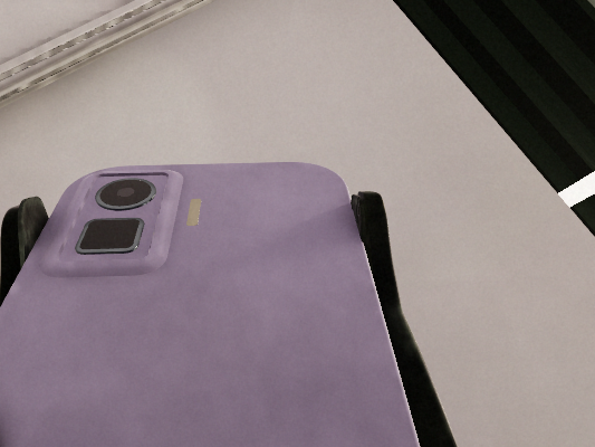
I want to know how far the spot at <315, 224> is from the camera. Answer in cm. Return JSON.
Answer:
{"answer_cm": 13.0}
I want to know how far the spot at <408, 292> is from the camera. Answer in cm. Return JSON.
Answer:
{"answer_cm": 61.2}
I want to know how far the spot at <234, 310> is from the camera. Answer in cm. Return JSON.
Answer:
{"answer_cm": 10.6}
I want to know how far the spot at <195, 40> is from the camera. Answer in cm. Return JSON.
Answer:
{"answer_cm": 68.1}
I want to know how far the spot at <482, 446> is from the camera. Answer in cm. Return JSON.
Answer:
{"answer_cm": 57.0}
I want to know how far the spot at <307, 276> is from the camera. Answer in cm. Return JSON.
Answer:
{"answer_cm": 11.4}
